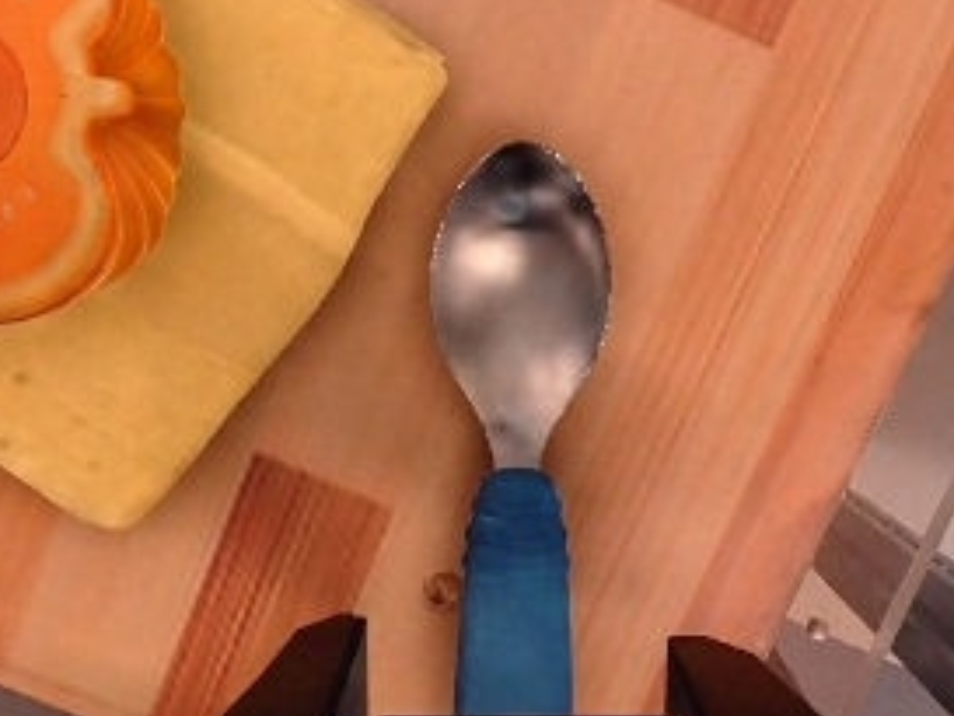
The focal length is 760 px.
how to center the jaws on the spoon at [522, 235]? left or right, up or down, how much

0.001 meters right, then 0.074 meters up

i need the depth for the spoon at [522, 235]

Around 0.136 meters

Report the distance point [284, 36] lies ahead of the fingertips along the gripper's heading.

Around 0.017 meters

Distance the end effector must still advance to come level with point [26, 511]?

Around 0.026 meters

